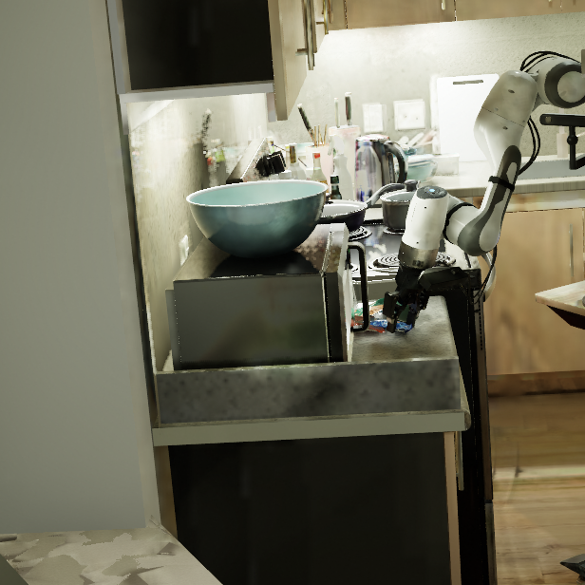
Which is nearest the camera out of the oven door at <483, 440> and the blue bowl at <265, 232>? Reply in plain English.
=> The blue bowl is the nearer one.
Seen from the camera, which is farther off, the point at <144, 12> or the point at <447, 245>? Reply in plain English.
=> I think the point at <447, 245>.
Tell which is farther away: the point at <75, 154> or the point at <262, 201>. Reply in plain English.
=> That's the point at <262, 201>.
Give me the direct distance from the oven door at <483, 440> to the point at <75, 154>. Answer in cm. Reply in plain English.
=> Estimated: 160 centimeters.
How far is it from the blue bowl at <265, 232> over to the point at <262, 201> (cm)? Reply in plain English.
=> That's roughly 26 centimeters.
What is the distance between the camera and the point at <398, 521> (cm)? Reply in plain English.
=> I'd say 266 centimeters.
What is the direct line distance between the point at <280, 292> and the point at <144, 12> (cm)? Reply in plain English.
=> Roughly 59 centimeters in a straight line.
